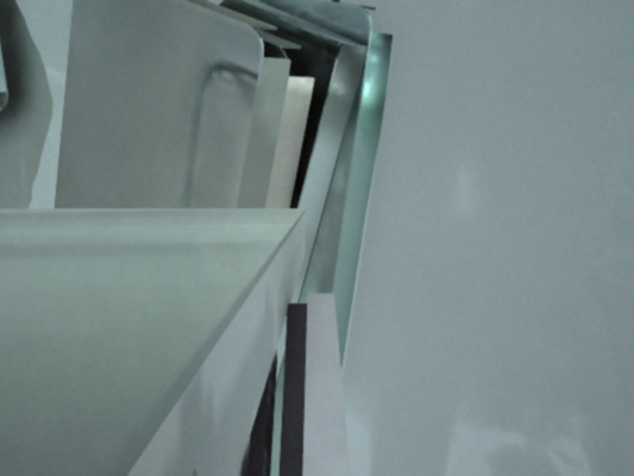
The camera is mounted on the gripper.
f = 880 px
[INFO] estimated depth of the spot at x=307, y=125: 0.349 m
[INFO] the spot at x=61, y=332 range from camera: 0.049 m
[INFO] measured distance the spot at x=89, y=443 to the spot at x=35, y=169: 0.569 m
